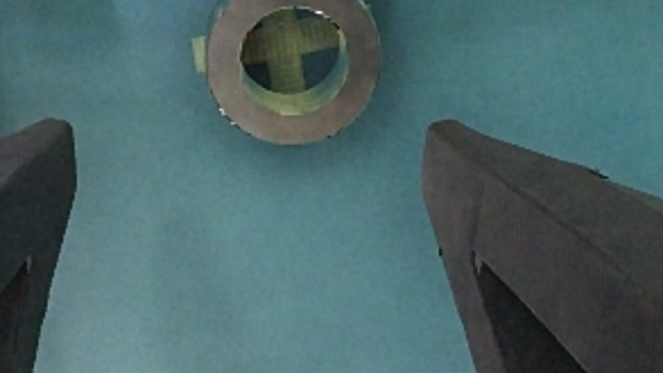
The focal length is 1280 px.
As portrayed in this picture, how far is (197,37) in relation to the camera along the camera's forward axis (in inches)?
7.44

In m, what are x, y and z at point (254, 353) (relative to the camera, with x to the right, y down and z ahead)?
(-0.013, 0.027, 0.207)

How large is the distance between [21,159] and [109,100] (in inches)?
2.08

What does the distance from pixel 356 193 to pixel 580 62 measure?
1.53 inches

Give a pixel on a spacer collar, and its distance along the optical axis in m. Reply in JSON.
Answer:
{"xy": [274, 123], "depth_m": 0.183}

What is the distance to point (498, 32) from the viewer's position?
0.634 ft

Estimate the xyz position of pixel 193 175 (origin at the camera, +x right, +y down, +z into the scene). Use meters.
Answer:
(-0.021, -0.002, 0.196)

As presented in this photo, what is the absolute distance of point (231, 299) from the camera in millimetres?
204

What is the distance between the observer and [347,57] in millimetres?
181

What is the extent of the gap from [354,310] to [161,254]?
32mm

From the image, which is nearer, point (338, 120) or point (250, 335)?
point (338, 120)

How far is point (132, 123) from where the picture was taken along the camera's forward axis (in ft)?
0.63

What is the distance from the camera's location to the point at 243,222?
200mm

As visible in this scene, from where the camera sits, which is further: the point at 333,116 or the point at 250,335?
the point at 250,335

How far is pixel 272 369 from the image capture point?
0.21 m

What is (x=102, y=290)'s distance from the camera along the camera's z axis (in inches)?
7.92
